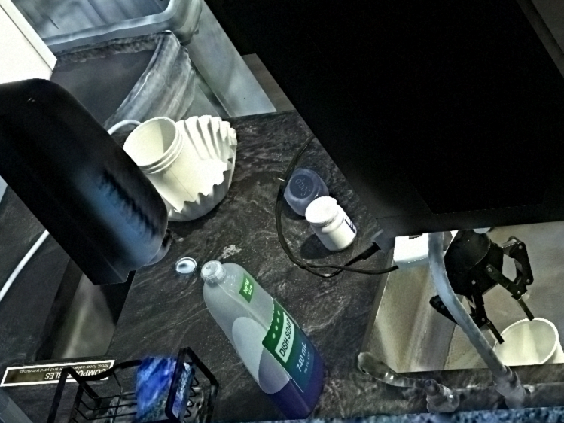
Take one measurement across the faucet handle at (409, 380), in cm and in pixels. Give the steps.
True span ≈ 10.7 cm
Opposite edges: (358, 359), (438, 393)
Apparent span = √((438 - 358)² + (393 - 359)²) = 87 px
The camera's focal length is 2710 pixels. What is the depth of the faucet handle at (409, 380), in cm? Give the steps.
Distance = focal length × true span / apparent span = 2710 × 10.7 / 87 = 333.3 cm
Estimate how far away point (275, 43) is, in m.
2.74
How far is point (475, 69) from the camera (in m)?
2.68
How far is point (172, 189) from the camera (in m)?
3.77
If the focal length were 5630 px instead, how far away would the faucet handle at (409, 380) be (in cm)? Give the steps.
Distance = focal length × true span / apparent span = 5630 × 10.7 / 87 = 692.4 cm
